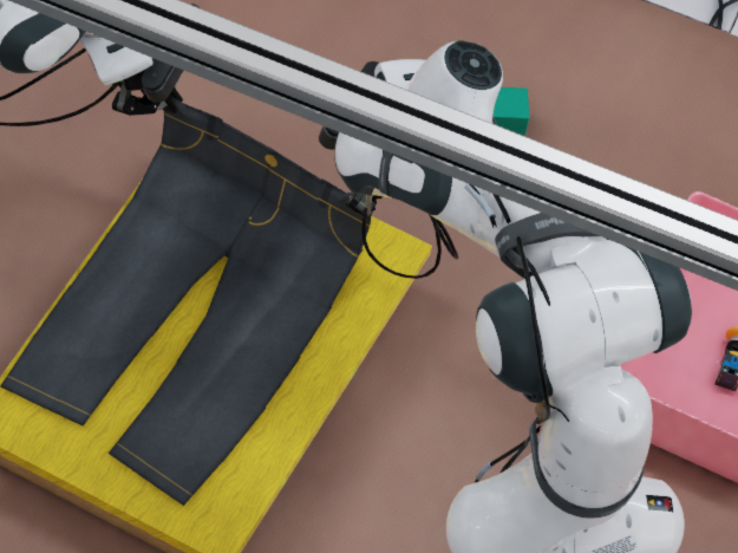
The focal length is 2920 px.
I want to know how far the yellow platform seen at (23,448) is from the camera. (in cm) Number only. -> 344
In this picture, how far from the camera is the spot at pixel (197,474), in cm? Number only. -> 344
Check which of the spot at pixel (542,235) and the spot at pixel (426,464) is farther from the camera. -> spot at pixel (426,464)
What distance separates the spot at pixel (426,464) from the yellow platform seen at (23,448), in cm? Number only. -> 50
